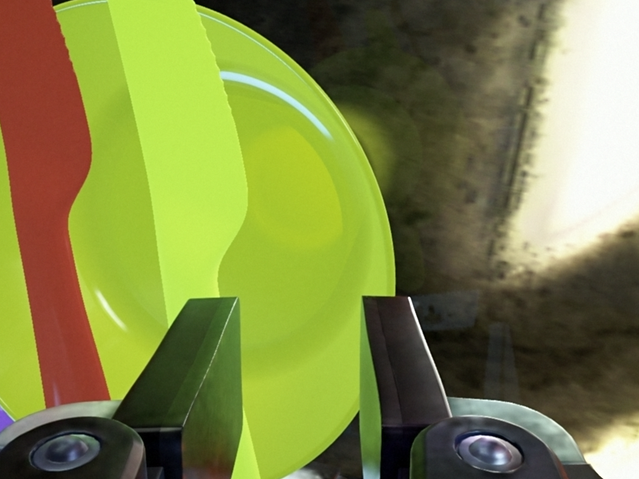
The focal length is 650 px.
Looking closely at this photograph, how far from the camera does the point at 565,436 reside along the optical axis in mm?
62

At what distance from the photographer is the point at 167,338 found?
0.260 feet

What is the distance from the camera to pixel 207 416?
0.071 metres

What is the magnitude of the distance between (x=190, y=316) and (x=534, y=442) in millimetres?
49

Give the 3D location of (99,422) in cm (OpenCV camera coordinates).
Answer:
(-1.9, 1.6, 5.5)

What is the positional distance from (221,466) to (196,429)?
0.054ft

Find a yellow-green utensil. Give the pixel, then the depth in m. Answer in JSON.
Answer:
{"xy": [180, 61], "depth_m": 0.131}

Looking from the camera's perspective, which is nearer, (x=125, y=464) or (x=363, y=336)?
(x=125, y=464)

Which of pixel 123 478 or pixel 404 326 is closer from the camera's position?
pixel 123 478

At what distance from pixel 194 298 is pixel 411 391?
0.126 ft

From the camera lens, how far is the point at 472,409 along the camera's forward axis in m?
0.068

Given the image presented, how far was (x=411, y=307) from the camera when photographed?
88 mm

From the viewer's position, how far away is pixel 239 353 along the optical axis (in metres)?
0.094

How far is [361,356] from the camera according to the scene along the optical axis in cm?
9.1

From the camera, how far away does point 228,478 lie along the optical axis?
0.084 metres

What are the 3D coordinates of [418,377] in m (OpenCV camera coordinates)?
(0.010, 0.015, 0.068)
